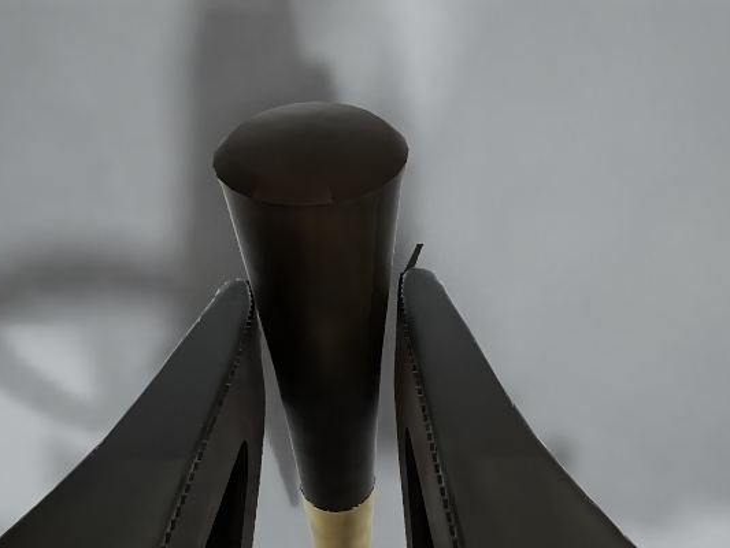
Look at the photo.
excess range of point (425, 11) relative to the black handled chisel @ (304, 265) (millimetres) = 41
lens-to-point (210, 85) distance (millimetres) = 113
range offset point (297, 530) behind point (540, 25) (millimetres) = 49
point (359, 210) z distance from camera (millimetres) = 63
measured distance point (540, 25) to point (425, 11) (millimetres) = 17
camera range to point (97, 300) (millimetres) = 132
